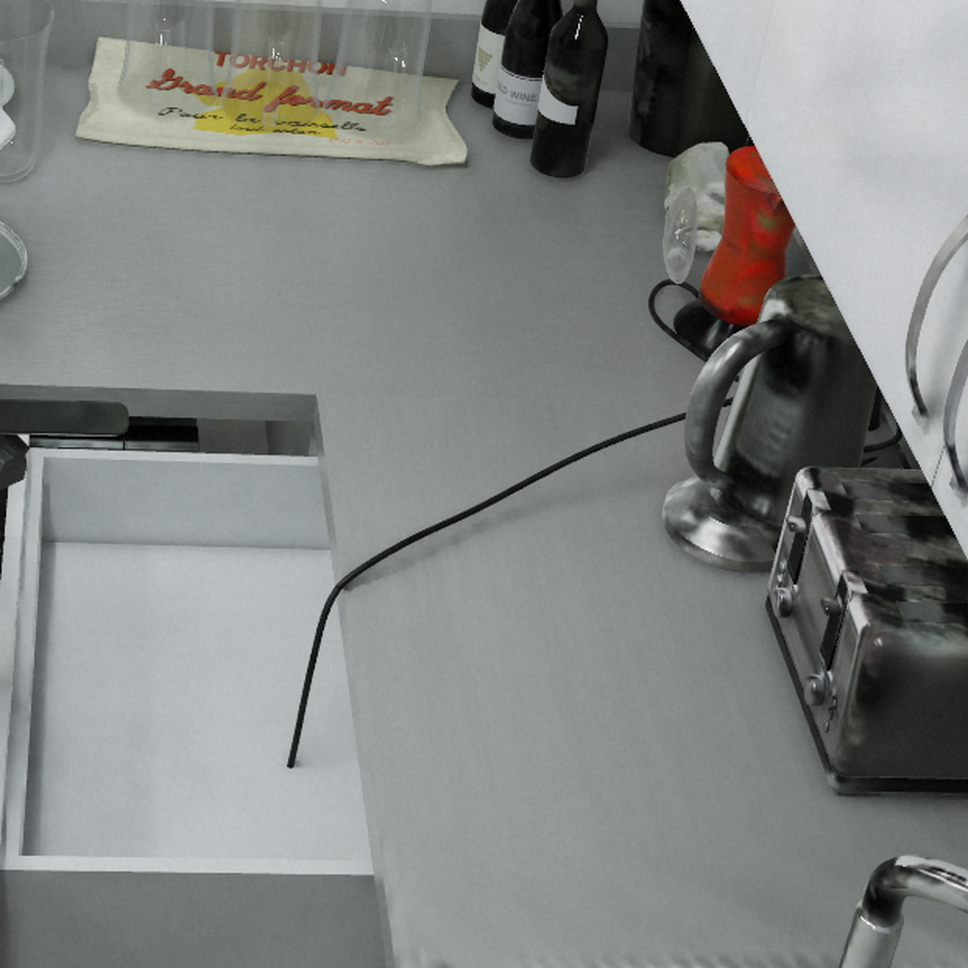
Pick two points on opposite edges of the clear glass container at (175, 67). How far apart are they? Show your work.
Physical size ≈ 11.5 cm
Opposite edges: (126, 28), (213, 28)
Apparent size = 213 - 126 = 87 px
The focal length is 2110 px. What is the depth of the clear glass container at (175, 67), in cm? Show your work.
Depth = focal length · physical size / apparent size = 2110 · 11.5 / 87 = 278.9 cm
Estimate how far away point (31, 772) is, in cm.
207.2
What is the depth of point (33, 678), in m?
2.183
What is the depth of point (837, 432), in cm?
206.9
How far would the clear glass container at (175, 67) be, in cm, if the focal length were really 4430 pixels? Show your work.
Depth = focal length · physical size / apparent size = 4430 · 11.5 / 87 = 585.6 cm
